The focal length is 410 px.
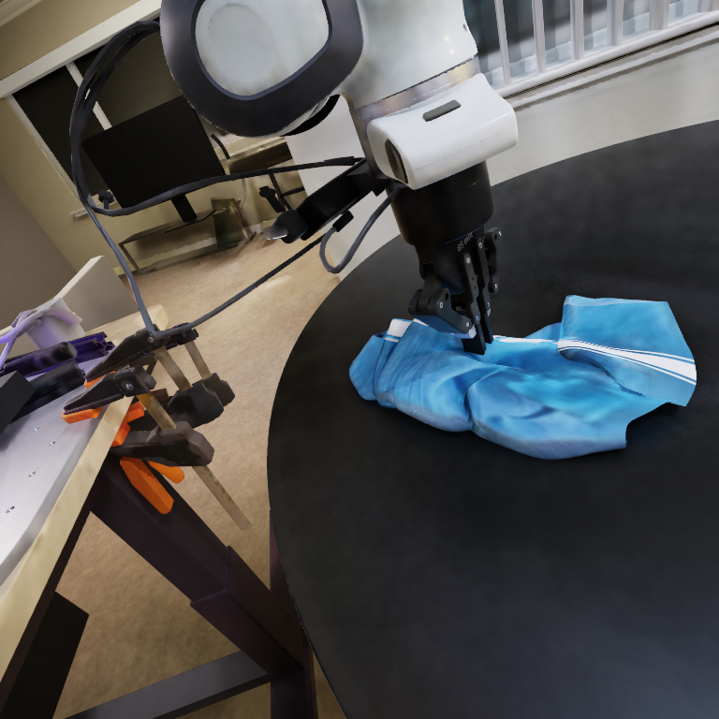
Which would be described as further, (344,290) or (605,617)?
(344,290)

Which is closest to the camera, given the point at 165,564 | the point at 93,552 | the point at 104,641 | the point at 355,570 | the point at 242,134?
the point at 242,134

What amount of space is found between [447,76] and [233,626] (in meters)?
0.761

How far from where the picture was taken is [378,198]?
1209mm

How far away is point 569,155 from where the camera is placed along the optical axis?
1.070 m

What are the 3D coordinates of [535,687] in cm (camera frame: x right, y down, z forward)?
(9.1, 16.9, 21.1)

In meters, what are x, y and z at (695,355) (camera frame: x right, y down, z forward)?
(0.281, -0.004, 0.344)

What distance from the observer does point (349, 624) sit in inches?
10.38

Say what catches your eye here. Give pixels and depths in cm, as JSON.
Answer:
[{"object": "blue kitchen towel", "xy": [535, 380], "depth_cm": 33.7}]

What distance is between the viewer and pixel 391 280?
64.7 centimetres

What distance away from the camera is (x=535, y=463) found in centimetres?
31.2

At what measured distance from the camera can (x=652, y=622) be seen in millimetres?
216

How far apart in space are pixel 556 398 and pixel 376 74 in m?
0.259

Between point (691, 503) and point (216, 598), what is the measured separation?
0.605 meters

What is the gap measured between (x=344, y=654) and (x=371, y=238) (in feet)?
3.866

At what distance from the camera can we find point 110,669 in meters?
1.095

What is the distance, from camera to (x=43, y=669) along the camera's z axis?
2.722 ft
